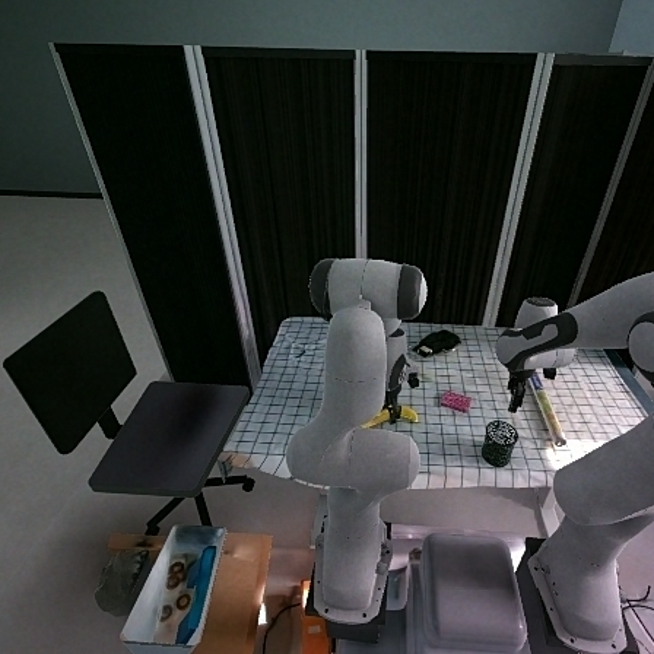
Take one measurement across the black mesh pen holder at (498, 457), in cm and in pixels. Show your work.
Physical size ≈ 13.0 cm
Opposite edges: (495, 466), (504, 422)
Size in the image = √((504 − 495)² + (466 − 422)²) = 45 px
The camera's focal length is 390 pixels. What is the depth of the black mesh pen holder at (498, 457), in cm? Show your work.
Depth = focal length × physical size / size in the image = 390 × 13.0 / 45 = 112.7 cm
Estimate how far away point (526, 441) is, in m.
1.219
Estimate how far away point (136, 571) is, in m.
1.412
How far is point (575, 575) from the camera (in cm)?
79.9
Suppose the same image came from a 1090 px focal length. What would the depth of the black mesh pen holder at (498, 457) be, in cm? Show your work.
Depth = focal length × physical size / size in the image = 1090 × 13.0 / 45 = 314.9 cm
